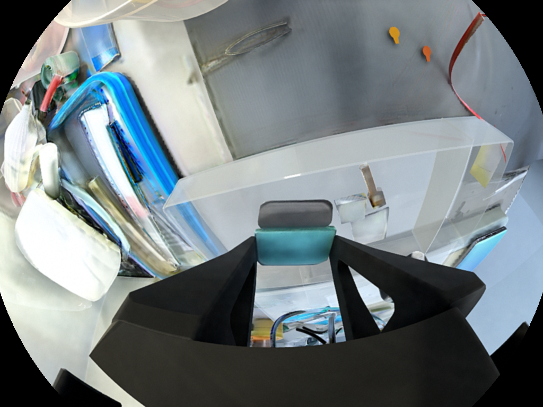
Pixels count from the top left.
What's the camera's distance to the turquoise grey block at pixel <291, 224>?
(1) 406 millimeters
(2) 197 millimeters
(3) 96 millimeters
3
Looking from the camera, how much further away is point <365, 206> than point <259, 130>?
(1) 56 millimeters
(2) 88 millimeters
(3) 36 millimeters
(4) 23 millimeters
4
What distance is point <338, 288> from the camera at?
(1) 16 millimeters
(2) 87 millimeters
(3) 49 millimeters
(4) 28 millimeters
2
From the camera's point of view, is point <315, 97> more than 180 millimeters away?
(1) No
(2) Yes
1
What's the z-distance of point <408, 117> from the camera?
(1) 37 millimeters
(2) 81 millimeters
2
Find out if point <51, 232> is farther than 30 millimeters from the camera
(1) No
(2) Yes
2
